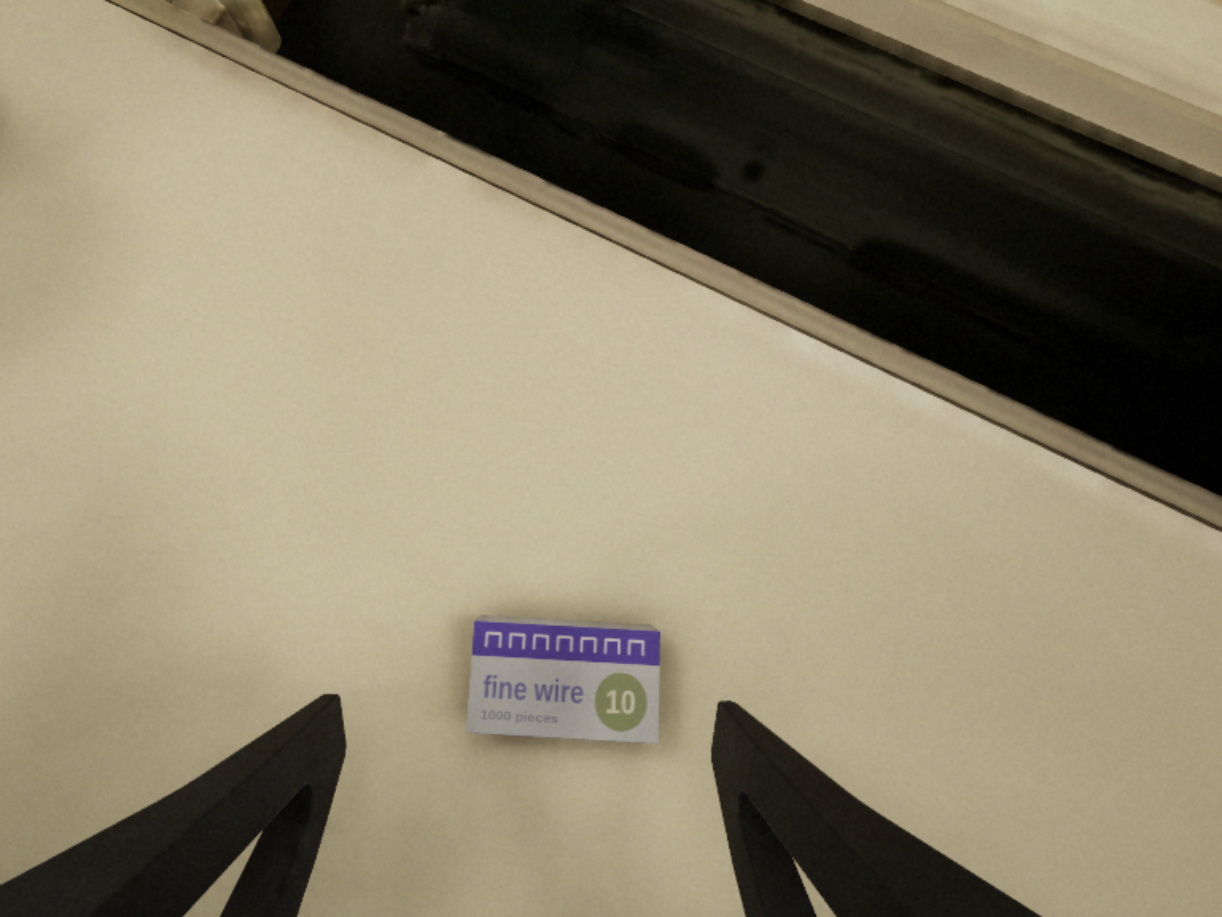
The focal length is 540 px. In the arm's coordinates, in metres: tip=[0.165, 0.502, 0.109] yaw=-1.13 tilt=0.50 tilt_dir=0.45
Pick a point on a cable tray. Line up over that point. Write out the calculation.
Cable tray: pixel (883, 18)
Going straight down, the gripper lands at: (534, 676)
Error right in the image ≈ 0.084 m
Error up in the image ≈ 0.165 m
Image right, in the arm's axes = (cos(yaw), sin(yaw)) = (cos(-1.13), sin(-1.13)) = (0.427, -0.904)
Image up, in the arm's axes = (-sin(yaw), cos(yaw)) = (0.904, 0.427)
Move = error right × image right + error up × image up = 0.084 × (0.427, -0.904) + 0.165 × (0.904, 0.427) = (0.185, -0.005) m
Goal = tip + move = (0.165, 0.502) + (0.185, -0.005) = (0.350, 0.497) m
Distance to move = √(0.185² + (-0.005)²) = 0.185 m
Already lined up (within 0.02 m)? 0.185 ≥ 0.02, so no
